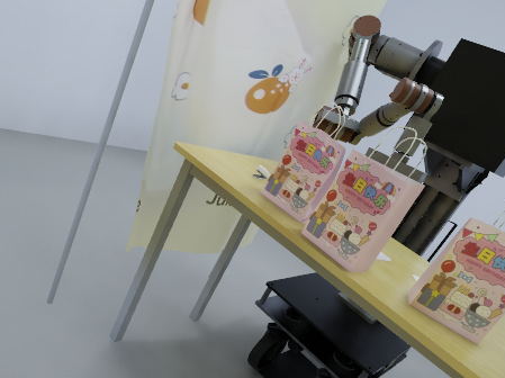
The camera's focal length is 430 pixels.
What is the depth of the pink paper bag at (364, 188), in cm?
90.4
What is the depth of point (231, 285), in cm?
229.0
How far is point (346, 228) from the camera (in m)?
0.93
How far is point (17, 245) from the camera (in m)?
1.80
